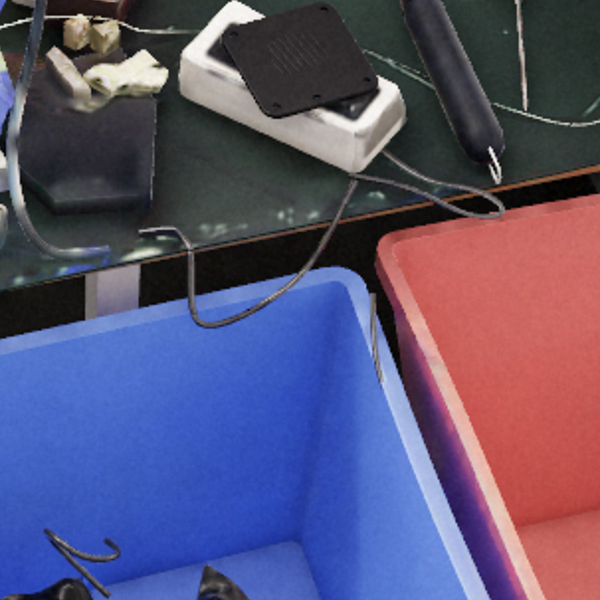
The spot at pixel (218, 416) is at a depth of 331 cm.
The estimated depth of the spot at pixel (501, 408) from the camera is 343 cm.
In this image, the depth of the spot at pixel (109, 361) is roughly 322 cm.
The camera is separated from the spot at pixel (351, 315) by 324 cm.
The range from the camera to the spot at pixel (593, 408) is 346 cm.
